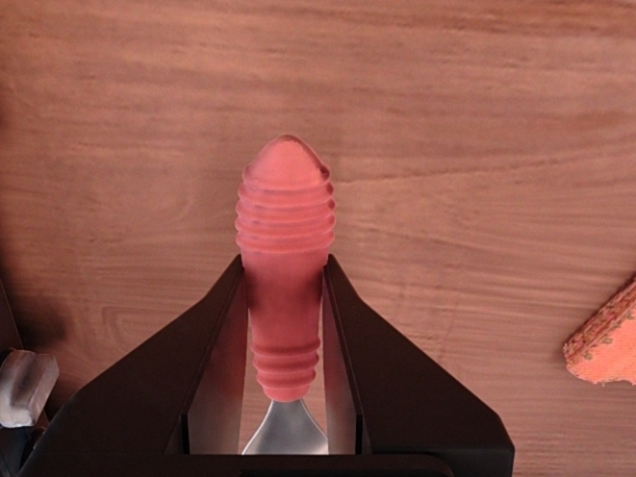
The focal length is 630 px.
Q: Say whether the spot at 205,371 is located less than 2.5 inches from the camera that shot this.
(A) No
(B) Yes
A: A
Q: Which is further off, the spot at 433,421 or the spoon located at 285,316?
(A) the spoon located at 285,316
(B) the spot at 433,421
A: A
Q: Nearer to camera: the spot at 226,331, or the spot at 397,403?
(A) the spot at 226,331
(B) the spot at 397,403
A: B
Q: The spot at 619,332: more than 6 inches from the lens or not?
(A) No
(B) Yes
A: B
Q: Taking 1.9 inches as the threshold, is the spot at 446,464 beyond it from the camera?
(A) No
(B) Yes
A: B
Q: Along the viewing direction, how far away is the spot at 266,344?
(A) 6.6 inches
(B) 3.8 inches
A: A
